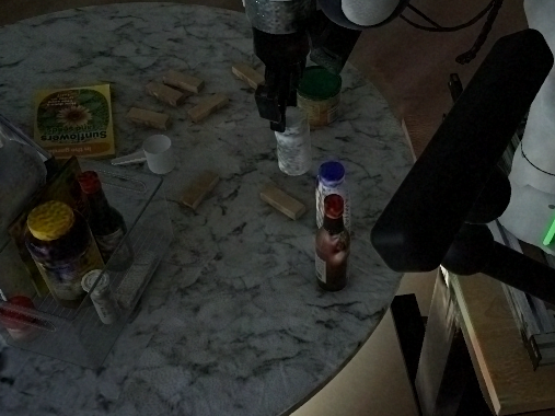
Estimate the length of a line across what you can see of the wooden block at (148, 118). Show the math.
Actual size: about 8.0 cm
Opposite edges: (127, 114), (170, 123)
Size in the image = sqrt((170 - 127)^2 + (123 - 114)^2) = 44 px
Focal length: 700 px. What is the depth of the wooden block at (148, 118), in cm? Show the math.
Depth = focal length * actual size / size in the image = 700 * 8.0 / 44 = 127.3 cm
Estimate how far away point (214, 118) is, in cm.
126.1
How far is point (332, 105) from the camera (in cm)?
122.8
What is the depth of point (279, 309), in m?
1.001
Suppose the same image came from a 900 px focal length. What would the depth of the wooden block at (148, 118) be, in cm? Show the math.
Depth = focal length * actual size / size in the image = 900 * 8.0 / 44 = 163.6 cm
